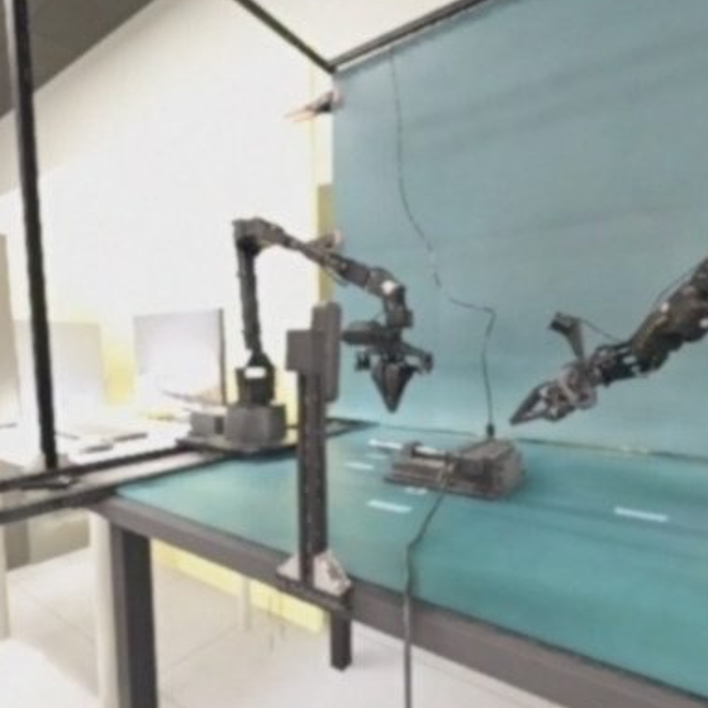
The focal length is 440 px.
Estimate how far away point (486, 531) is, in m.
0.520
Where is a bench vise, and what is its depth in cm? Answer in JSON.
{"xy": [427, 469], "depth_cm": 70.5}
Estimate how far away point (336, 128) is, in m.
1.273
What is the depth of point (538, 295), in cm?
101.9
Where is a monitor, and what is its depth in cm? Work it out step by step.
Pixel: (177, 353)
Edges: (178, 311), (181, 407)
Size in the image = √((181 − 178)² + (407 − 311)²) = 96 px
True size ≈ 32.1 cm
Distance = focal length × true size / size in the image = 440 × 32.1 / 96 = 147.1 cm
